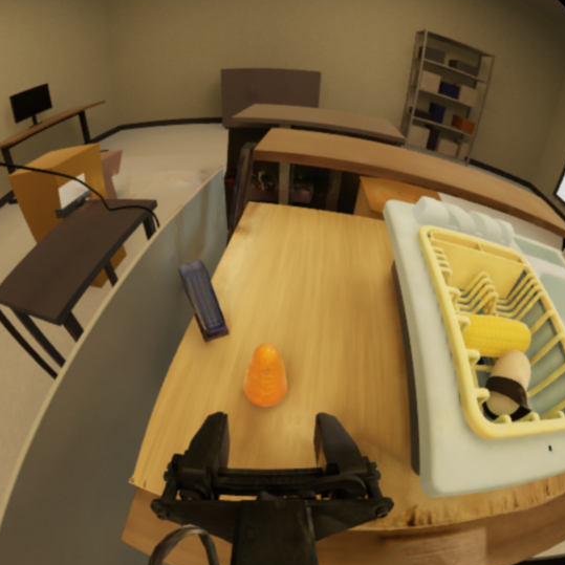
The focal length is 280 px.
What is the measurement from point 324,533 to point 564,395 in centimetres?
20.5

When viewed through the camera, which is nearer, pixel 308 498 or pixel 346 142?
pixel 308 498

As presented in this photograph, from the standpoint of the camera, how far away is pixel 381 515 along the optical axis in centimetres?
8.5

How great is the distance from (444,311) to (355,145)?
36.8 centimetres

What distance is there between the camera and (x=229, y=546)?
12.7 cm

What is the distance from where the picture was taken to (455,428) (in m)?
0.108

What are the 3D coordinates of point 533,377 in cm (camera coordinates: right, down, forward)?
(22.1, 8.0, 17.0)

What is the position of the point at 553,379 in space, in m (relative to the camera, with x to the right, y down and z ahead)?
(0.221, 0.075, 0.145)

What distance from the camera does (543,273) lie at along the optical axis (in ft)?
0.691

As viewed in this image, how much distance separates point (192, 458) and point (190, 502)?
0.073 feet

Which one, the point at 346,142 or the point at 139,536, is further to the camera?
the point at 346,142

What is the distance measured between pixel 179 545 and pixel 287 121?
1319mm

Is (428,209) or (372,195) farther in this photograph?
(372,195)

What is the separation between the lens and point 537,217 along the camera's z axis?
1.096ft

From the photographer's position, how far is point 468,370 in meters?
0.123

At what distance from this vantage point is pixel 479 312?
0.778ft

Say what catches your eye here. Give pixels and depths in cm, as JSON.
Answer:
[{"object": "orange toy carrot", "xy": [263, 365], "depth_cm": 16.8}, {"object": "yellow dish rack", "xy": [450, 275], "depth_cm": 18.5}]

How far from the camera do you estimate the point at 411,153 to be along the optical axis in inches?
17.27
